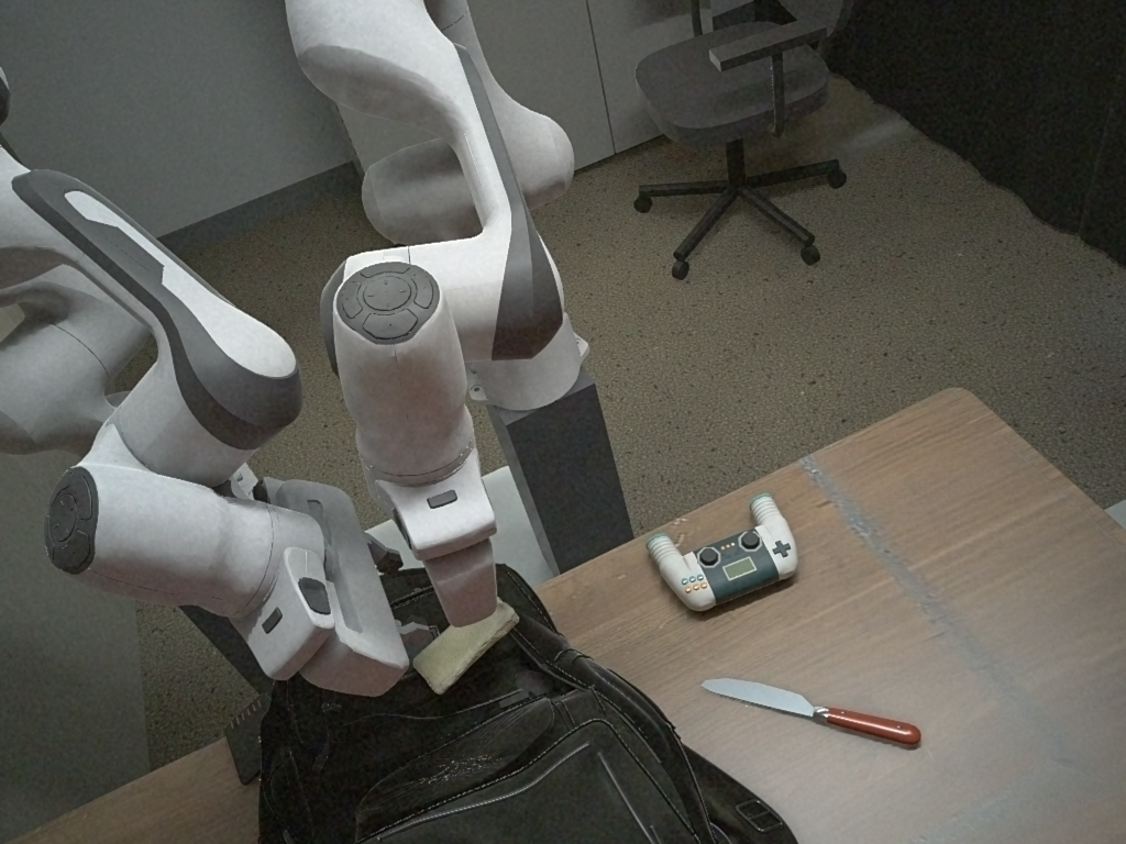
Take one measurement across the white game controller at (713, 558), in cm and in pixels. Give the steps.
Actual size ≈ 15.2 cm
Edges: (664, 578), (790, 529)
Apparent size = √((790 − 664)² + (578 − 529)²) = 135 px
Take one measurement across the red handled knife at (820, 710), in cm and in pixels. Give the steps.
Actual size ≈ 21.4 cm
Edges: (707, 680), (921, 738)
Apparent size = √((921 − 707)² + (738 − 680)²) = 222 px
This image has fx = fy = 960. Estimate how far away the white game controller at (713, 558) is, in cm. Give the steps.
Depth = focal length × actual size / apparent size = 960 × 15.2 / 135 = 108.1 cm
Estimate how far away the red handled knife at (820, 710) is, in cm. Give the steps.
Depth = focal length × actual size / apparent size = 960 × 21.4 / 222 = 92.5 cm
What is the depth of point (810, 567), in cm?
108.8
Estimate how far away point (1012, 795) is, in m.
0.886
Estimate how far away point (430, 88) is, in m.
0.745
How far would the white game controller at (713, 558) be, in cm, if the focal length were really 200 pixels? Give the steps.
Depth = focal length × actual size / apparent size = 200 × 15.2 / 135 = 22.5 cm
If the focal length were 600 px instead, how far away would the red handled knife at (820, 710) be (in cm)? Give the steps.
Depth = focal length × actual size / apparent size = 600 × 21.4 / 222 = 57.8 cm
